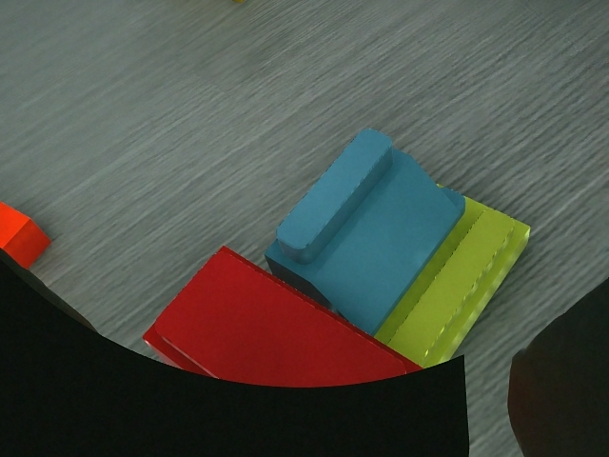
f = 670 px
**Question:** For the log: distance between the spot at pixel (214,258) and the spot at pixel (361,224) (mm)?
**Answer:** 40mm

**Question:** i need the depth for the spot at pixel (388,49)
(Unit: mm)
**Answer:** 264mm

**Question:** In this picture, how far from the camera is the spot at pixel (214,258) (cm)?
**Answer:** 17.1cm

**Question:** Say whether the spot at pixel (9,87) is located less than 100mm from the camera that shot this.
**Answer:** no

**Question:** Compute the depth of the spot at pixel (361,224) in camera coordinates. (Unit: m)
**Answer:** 0.180m

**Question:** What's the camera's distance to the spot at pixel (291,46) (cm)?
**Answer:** 27.5cm

